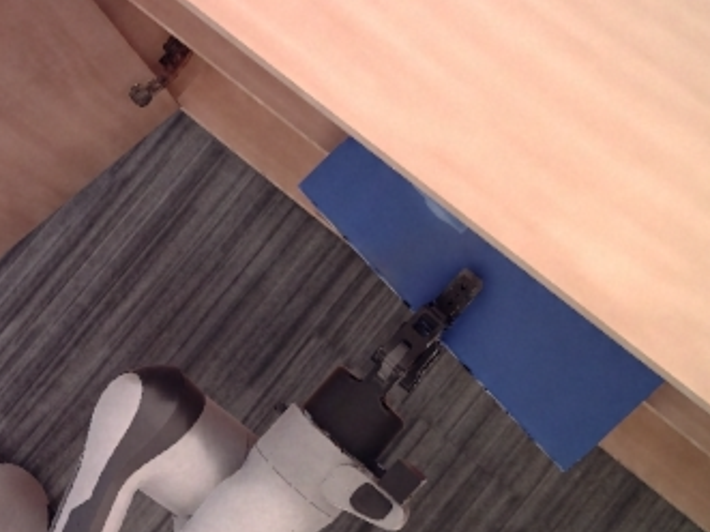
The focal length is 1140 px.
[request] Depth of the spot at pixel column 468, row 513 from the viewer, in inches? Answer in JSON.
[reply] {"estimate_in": 55.0}
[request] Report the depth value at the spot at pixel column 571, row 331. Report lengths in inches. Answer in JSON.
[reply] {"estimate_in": 35.9}
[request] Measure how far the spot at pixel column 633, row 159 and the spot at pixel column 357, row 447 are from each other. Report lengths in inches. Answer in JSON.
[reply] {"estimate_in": 16.6}
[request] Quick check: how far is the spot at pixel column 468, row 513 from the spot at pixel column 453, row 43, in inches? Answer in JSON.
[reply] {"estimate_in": 36.5}
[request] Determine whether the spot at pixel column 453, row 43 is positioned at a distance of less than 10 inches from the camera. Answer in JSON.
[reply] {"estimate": false}
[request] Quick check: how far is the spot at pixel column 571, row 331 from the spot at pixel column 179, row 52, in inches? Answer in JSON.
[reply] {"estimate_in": 26.2}
